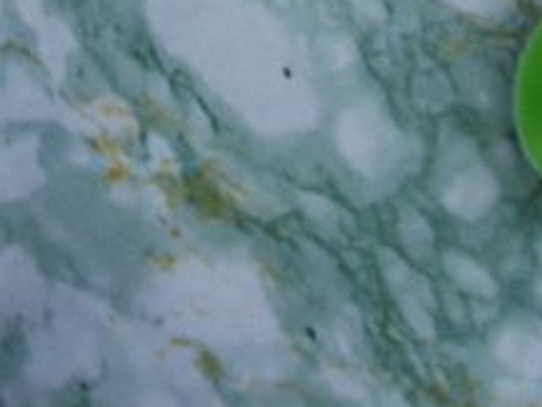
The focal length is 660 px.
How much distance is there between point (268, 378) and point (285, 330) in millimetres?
18

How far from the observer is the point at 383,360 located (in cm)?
22.8

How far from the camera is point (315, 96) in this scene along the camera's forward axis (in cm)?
23.0

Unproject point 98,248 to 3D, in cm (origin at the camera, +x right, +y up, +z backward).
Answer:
(-6.2, -1.7, -23.4)

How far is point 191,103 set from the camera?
0.23 m

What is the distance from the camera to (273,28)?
0.760 ft

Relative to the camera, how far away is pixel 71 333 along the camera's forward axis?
23.4 centimetres

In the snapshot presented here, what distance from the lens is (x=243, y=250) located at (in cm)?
23.1

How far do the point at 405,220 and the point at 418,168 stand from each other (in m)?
0.02

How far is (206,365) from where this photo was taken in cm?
23.1

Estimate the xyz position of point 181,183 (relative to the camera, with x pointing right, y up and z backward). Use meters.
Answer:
(-0.032, 0.007, -0.232)

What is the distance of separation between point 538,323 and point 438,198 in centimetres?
6.0

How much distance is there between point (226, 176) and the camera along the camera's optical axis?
0.23 meters

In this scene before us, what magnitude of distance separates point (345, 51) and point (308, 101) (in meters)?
0.02

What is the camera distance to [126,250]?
23.3cm

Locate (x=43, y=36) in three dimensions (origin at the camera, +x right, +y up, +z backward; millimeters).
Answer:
(-88, 61, -236)
